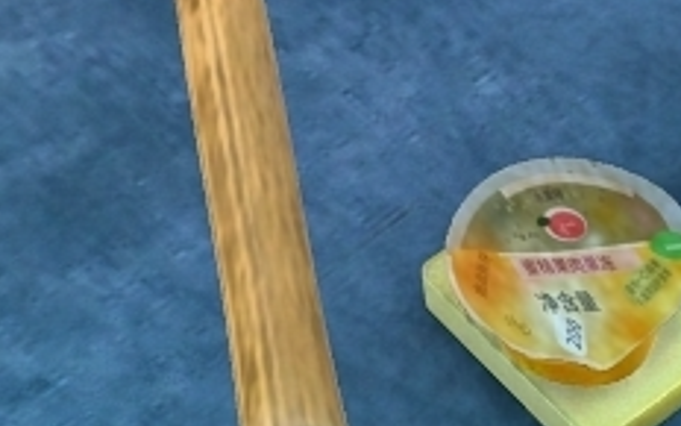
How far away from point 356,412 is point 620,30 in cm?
24.7

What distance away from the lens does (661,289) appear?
56.1 centimetres

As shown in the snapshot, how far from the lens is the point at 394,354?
627 millimetres

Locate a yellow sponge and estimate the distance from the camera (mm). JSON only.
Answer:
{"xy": [629, 412], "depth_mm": 569}

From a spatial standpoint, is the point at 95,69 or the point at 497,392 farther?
the point at 95,69

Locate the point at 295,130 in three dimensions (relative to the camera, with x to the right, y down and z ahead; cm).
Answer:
(-2.2, -4.0, 70.6)

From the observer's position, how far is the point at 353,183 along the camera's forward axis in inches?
26.91

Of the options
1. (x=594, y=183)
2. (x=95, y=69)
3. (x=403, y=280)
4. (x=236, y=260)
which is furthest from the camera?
(x=95, y=69)

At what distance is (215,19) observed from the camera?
372mm

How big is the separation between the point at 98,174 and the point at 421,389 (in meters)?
0.20

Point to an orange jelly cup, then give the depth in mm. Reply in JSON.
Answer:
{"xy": [550, 245], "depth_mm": 579}

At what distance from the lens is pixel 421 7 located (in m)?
0.75

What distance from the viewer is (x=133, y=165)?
2.305 feet

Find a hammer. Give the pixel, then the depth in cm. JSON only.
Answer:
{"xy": [295, 354], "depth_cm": 32.4}

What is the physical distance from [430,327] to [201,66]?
0.951 feet

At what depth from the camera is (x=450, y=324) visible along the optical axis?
24.50 inches

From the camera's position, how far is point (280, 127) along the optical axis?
0.36 meters

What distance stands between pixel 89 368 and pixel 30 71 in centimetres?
18.4

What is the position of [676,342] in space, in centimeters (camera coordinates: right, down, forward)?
(13.6, 5.2, 58.6)
